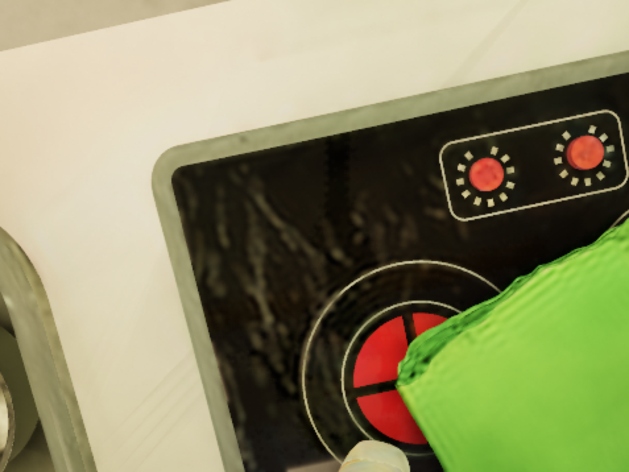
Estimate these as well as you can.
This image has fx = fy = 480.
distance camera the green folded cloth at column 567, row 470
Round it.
17 centimetres
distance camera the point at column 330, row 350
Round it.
18 centimetres
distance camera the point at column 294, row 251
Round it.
18 centimetres
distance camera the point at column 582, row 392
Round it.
17 centimetres
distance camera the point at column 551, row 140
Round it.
17 centimetres
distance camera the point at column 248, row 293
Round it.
18 centimetres
